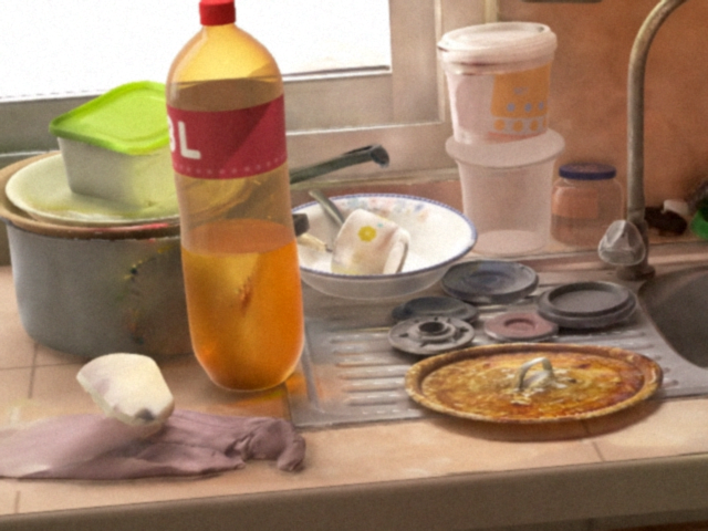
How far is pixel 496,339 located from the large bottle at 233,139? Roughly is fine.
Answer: about 0.4 metres
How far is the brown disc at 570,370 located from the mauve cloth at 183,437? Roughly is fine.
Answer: about 0.4 metres
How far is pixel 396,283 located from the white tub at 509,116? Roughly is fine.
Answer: about 0.2 metres
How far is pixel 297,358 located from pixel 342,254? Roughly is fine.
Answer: about 0.2 metres
